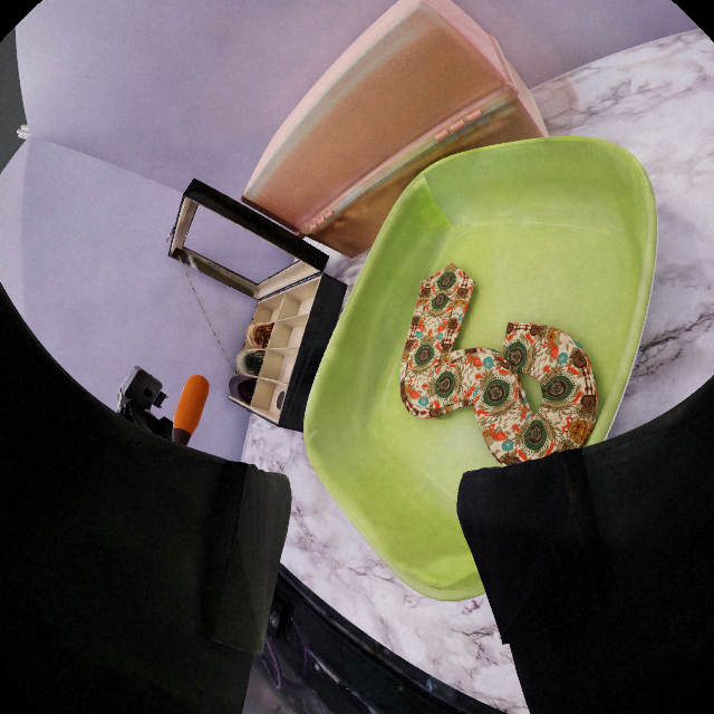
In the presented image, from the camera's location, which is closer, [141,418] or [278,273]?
[141,418]

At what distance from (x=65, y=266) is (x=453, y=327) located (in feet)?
2.706

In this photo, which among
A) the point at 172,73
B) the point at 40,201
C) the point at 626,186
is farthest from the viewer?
the point at 40,201

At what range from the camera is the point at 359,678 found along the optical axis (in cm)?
24.4

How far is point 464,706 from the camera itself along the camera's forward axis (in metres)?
0.164

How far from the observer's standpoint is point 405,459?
322 mm

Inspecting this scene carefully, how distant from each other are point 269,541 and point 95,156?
1.009 m

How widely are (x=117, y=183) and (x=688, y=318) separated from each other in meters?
1.052

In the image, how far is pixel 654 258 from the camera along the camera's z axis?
0.119 m

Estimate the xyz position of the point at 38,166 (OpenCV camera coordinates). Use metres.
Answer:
(-0.835, -0.498, 0.457)

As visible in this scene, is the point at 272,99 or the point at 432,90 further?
the point at 272,99

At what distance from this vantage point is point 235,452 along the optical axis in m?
0.738

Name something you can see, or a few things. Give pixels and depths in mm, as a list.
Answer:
- patterned curvy slab (435, 372): 316 mm

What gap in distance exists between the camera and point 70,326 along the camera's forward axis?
1.762 feet

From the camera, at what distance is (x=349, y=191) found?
382 millimetres

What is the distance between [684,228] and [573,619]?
29.2cm

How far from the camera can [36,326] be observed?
0.483 metres

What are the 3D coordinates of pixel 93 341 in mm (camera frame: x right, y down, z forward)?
(-591, -34, 568)
